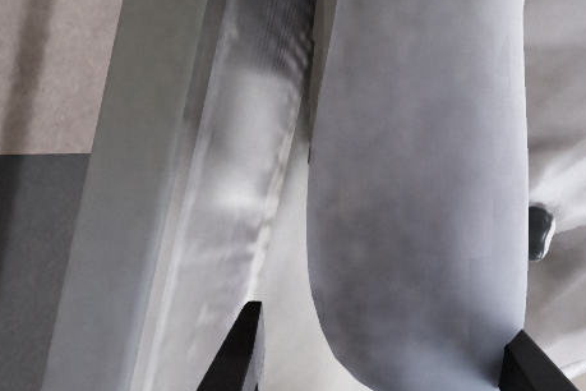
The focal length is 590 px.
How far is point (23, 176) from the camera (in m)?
1.14
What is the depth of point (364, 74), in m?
0.11
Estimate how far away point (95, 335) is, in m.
0.20
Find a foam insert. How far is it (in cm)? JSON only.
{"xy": [388, 95], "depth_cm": 10.3}
